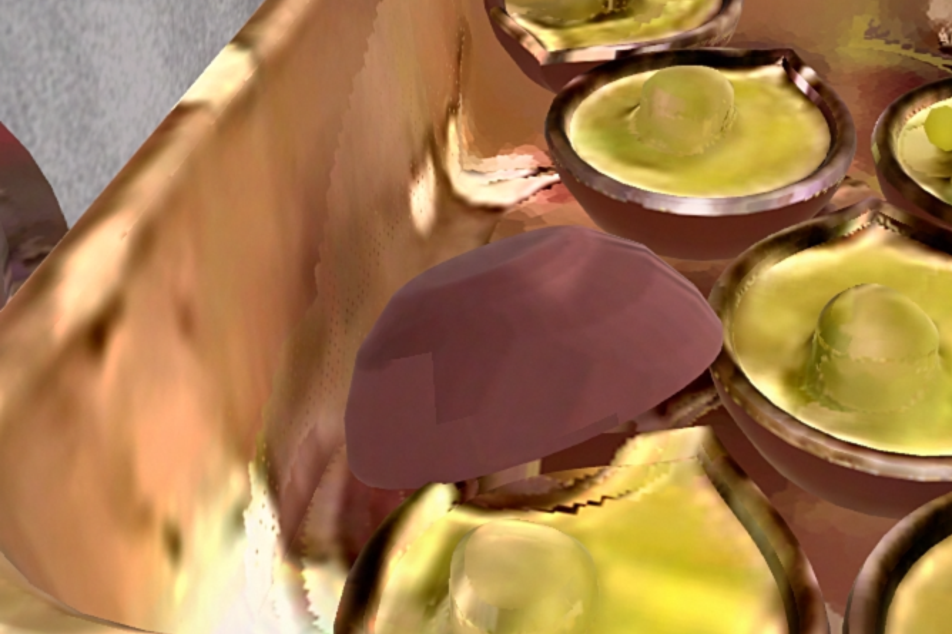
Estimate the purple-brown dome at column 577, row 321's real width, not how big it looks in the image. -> The purple-brown dome at column 577, row 321 measures 2.5 inches across.
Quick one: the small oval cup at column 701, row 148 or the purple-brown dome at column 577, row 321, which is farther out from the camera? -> Given the purple-brown dome at column 577, row 321 and the small oval cup at column 701, row 148, the farther one from the lens is the small oval cup.
